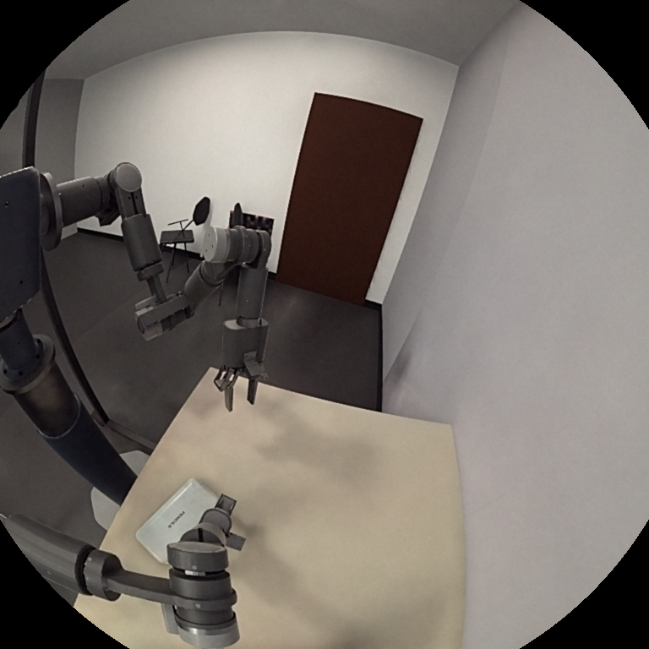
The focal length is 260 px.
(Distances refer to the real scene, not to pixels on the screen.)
- distance between the point at x=537, y=464 and the point at x=572, y=168: 723 millimeters
- point-to-point distance the point at x=166, y=423–the point at x=547, y=218: 1928 millimeters
- nearer the camera, the point at x=471, y=275 or the point at x=166, y=423: the point at x=471, y=275
- depth reading for the point at x=231, y=262: 396 millimeters
- estimated 3D distance, the point at x=231, y=262 to the point at x=189, y=400: 447 millimeters
- the point at x=572, y=168 depth value: 366 millimeters
- the point at x=547, y=218 depth: 491 millimeters
